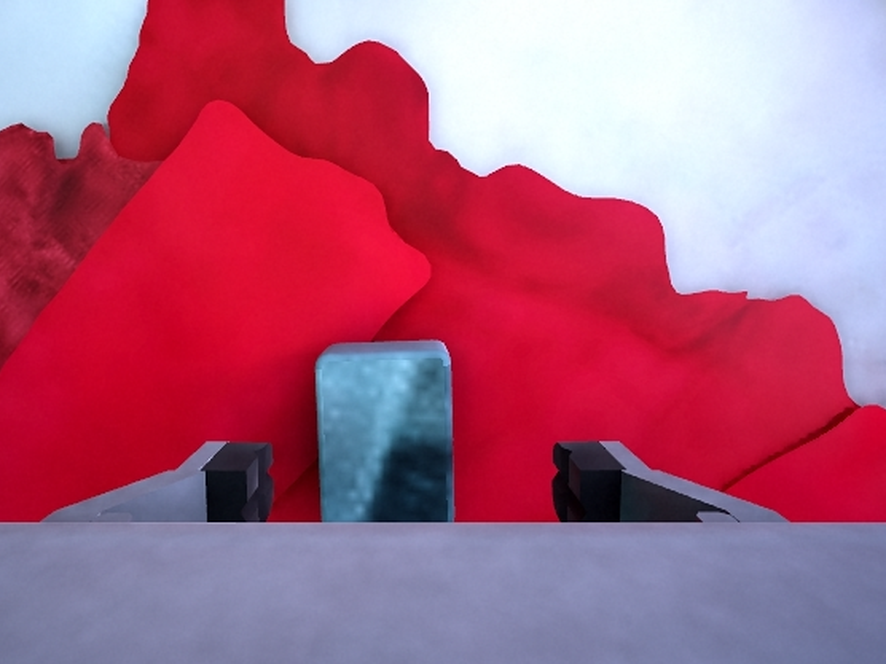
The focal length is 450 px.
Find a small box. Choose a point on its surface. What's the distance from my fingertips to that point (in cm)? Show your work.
Where the fingertips would meet: pixel (412, 468), depth ≈ 11.1 cm
Small box: pixel (372, 475), depth ≈ 15.2 cm
Forward = object depth - fingertip depth = 15.2 - 11.1 = 4.1 cm
Right of the fingertips ≈ -1.3 cm
Down from the fingertips ≈ 1.9 cm
Distance = sqrt(forward^2 + right^2 + down^2) = sqrt(4.1^2 + (-1.3)^2 + 1.9^2) = 4.7 cm
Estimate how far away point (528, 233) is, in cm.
17.6
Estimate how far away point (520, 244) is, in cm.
17.6
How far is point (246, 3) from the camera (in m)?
0.173
